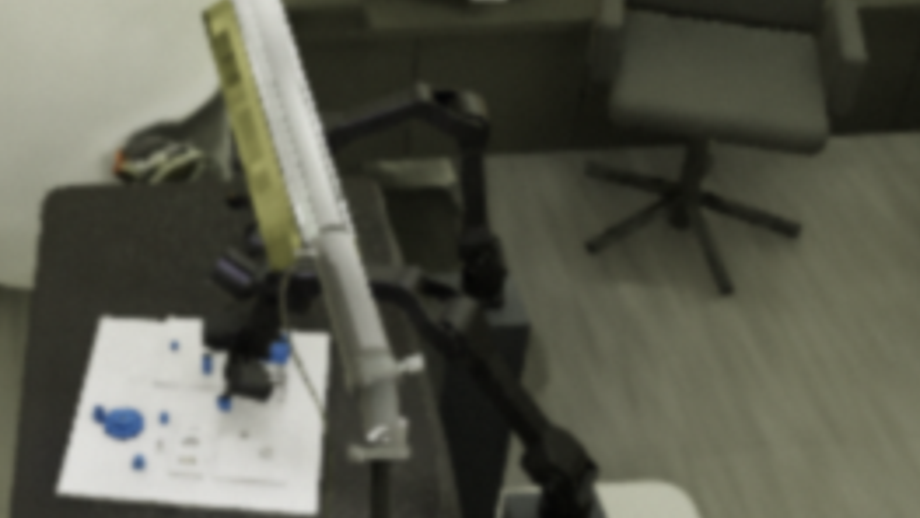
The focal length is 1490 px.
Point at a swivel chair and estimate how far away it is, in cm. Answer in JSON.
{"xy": [760, 71], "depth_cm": 361.4}
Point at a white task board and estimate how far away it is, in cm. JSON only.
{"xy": [278, 463], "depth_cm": 224.0}
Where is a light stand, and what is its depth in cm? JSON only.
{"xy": [323, 190], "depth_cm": 161.5}
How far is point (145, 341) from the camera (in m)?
2.457
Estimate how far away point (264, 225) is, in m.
1.650
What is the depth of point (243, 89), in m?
1.735
